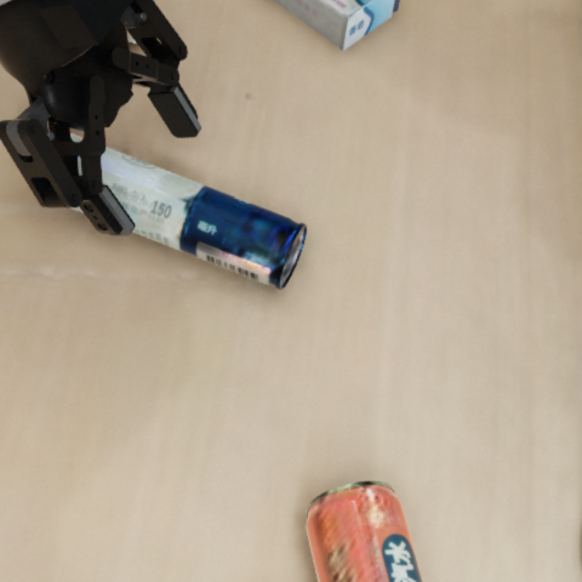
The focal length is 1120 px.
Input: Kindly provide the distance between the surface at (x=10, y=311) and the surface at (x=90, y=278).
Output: About 55 millimetres
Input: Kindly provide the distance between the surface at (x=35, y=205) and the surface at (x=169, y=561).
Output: About 274 millimetres
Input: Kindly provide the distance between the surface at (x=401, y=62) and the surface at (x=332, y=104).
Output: About 76 millimetres
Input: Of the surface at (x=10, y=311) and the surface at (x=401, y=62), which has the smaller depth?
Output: The surface at (x=10, y=311)
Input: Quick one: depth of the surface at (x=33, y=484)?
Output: About 665 millimetres
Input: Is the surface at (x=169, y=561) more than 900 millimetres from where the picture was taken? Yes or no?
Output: No
